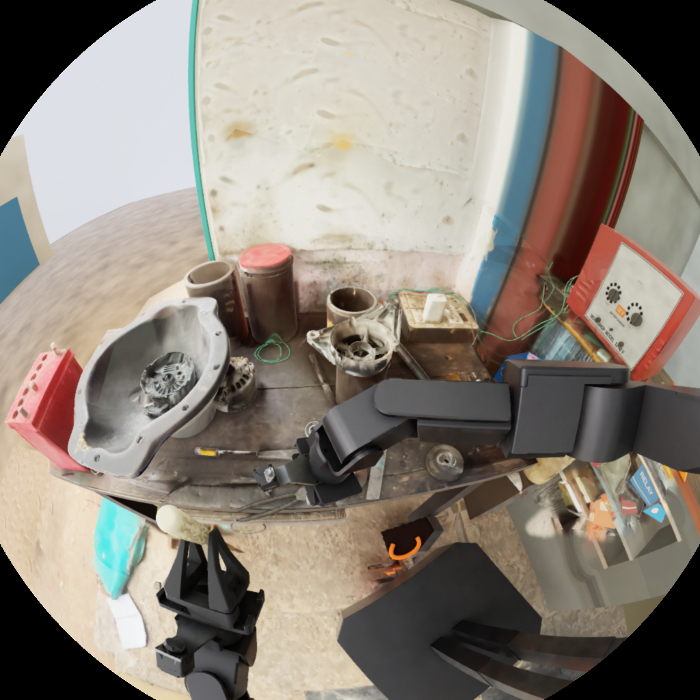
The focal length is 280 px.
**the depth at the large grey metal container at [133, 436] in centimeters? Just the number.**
35.6

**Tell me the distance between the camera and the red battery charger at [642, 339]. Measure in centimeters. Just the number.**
42.1

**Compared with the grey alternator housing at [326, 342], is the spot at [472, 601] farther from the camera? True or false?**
True.

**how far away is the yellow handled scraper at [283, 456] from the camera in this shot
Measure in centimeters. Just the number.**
47.5

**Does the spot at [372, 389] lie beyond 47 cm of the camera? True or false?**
False.

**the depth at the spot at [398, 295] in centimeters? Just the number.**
78.9

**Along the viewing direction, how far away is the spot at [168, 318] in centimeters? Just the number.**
51.9

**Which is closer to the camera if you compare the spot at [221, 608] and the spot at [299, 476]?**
spot at [221, 608]

